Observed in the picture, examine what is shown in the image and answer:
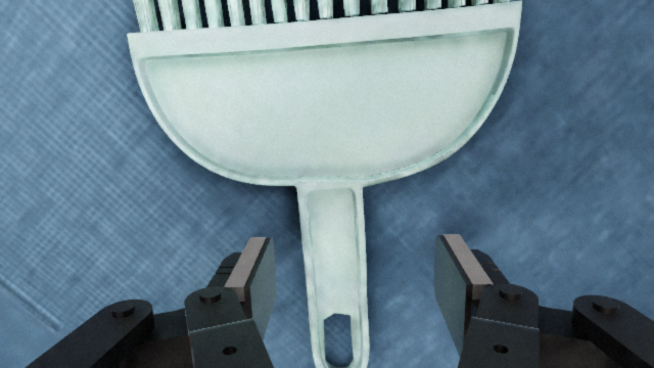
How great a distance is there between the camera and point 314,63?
15.3 centimetres

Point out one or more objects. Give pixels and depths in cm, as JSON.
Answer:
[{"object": "light green dustpan brush", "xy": [336, 130], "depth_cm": 15.8}]

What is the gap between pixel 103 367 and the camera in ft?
0.303

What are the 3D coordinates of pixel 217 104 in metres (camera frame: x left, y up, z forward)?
(0.036, 0.026, 0.157)

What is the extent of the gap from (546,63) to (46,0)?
0.162 meters

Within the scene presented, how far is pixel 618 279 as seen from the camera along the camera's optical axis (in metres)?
0.174

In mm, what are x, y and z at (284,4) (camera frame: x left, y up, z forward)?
(13, 56, 151)

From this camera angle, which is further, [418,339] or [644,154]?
[418,339]

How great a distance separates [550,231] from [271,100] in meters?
0.107

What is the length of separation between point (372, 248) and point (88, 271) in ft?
0.350

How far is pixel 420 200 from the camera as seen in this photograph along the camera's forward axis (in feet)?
0.556

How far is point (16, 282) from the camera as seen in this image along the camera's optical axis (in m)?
0.184

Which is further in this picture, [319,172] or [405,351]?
[405,351]

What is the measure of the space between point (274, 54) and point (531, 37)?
0.082 metres

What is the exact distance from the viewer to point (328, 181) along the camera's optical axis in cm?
16.0

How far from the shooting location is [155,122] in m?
0.166

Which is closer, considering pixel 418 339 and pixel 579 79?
pixel 579 79

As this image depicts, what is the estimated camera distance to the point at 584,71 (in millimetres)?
156
